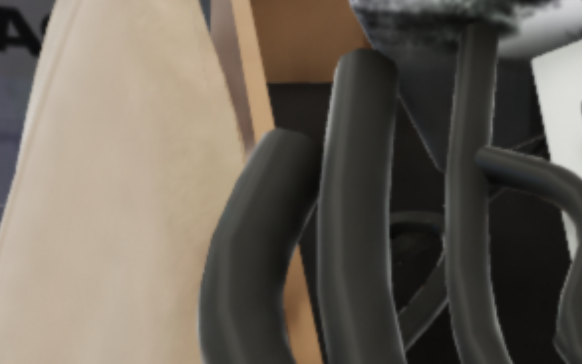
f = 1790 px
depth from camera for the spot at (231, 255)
The spot at (231, 255) sits about 247 mm away.
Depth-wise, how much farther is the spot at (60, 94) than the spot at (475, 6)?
Around 171 mm, I think.
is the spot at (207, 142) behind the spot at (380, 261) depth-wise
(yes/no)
yes
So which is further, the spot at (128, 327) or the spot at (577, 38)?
the spot at (128, 327)
